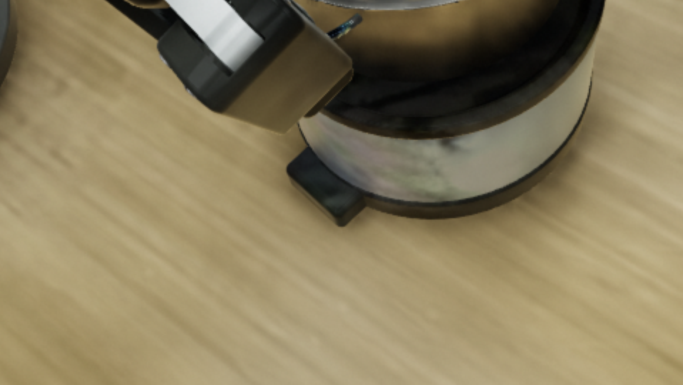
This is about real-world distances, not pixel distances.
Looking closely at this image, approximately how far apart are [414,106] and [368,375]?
0.10m

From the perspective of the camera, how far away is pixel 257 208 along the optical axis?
1.263ft

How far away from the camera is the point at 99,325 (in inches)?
14.58

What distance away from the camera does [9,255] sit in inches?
15.46

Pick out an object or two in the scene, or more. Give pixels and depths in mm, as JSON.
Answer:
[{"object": "silver pot", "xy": [516, 3], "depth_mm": 291}]

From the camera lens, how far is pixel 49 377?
0.36 meters

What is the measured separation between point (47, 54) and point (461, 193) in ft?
0.72

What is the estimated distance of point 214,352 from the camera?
0.36 metres

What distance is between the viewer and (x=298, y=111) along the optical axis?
237mm

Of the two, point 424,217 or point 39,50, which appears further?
point 39,50

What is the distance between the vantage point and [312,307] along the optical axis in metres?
0.36

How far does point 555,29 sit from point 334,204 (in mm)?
106

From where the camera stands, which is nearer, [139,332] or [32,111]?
[139,332]

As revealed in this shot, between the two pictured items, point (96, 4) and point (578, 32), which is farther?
point (96, 4)

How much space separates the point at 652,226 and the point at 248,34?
0.717 feet

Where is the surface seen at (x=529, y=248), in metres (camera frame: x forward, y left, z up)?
(0.358, -0.072, -0.022)

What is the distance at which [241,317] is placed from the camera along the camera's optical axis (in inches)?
14.28

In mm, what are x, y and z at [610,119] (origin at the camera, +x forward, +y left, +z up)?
(379, -109, 30)
